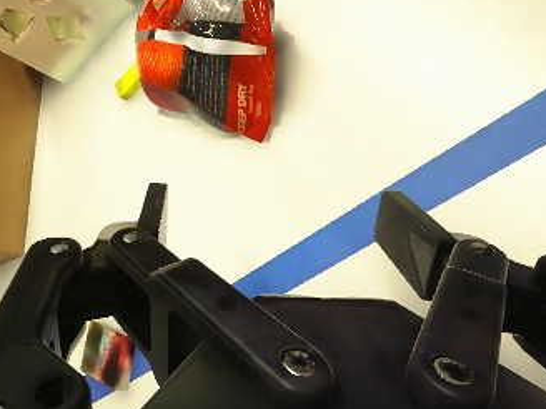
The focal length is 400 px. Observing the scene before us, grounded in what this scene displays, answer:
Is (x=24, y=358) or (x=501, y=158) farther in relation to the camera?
(x=501, y=158)

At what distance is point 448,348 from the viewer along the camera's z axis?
8.6 cm

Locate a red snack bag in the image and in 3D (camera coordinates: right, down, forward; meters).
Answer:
(180,30), at (-0.072, -0.131, 0.281)

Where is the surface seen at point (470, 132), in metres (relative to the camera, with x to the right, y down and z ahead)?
(0.100, -0.042, 0.247)

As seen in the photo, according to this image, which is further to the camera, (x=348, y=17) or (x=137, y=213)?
(x=137, y=213)

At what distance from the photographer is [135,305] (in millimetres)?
112

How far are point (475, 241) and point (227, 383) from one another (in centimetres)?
8.7

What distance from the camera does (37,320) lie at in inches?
3.00

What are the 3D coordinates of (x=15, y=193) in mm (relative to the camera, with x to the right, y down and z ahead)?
(-315, -11, 434)

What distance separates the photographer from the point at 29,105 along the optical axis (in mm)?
479

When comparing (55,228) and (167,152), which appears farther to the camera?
(55,228)

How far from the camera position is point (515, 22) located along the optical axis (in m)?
0.249

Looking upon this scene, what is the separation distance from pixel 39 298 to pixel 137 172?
0.993 feet

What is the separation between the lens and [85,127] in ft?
1.408

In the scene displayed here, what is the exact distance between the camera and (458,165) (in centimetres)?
24.6

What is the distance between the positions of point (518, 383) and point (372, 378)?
27mm

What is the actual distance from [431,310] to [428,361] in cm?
1.6

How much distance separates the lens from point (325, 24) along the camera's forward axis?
1.002ft
